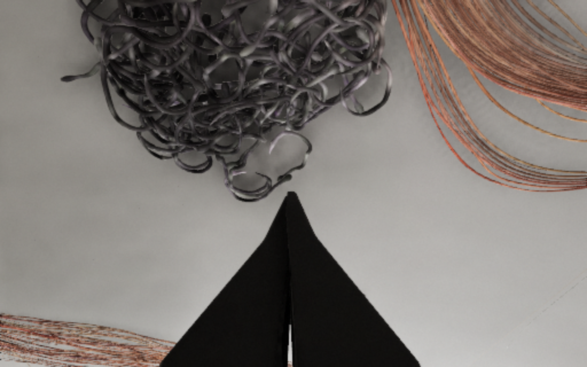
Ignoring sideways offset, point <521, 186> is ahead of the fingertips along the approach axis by 0.8 inches.
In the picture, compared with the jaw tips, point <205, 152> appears higher.
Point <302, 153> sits 5.0 inches from the camera.
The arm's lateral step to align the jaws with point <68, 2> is 2.7 inches to the left.
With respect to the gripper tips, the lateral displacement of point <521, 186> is 4.4 inches to the right.
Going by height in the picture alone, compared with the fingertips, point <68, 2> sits higher.
